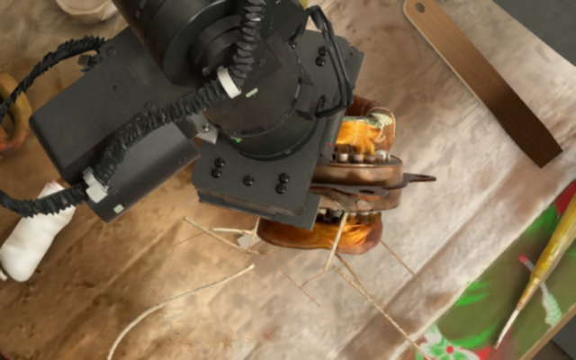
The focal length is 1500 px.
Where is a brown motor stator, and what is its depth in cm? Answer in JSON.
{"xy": [364, 184], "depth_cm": 90.2}
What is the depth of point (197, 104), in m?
0.652
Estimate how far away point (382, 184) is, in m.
0.911
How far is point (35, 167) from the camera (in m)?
1.131
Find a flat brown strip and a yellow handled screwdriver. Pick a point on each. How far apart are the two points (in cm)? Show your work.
Flat brown strip: pixel (448, 40), depth ~ 105.4 cm
Yellow handled screwdriver: pixel (553, 247), depth ~ 97.4 cm
Gap in the image plane ~ 15.4 cm
Depth gap = 105.4 - 97.4 = 8.0 cm
Total distance = sqrt(gap in the image plane**2 + depth gap**2) = sqrt(15.4**2 + 8.0**2) = 17.4 cm
